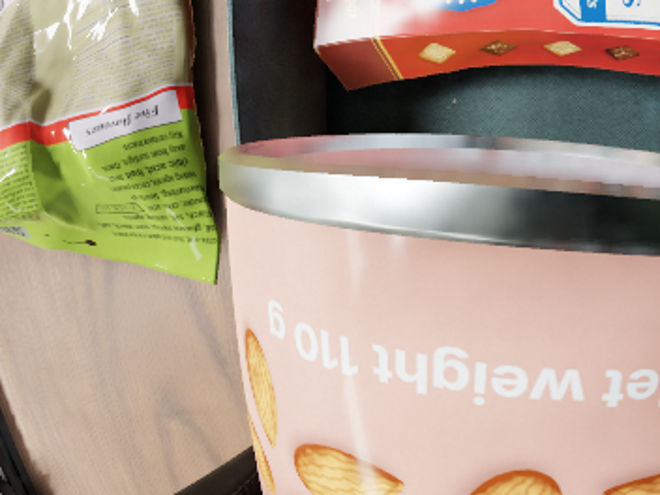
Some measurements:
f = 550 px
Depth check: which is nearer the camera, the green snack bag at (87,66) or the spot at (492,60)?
The spot at (492,60)
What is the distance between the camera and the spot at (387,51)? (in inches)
6.1 in
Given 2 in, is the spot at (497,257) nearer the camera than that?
Yes
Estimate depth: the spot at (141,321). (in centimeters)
26.6 cm
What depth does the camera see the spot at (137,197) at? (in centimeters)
22.1 cm
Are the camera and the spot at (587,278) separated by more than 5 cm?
No
